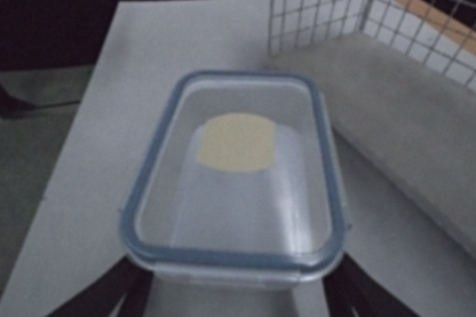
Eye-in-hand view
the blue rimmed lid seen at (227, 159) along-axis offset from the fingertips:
12 millimetres.
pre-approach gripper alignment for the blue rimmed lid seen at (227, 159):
Left by 4 millimetres, then up by 42 millimetres.
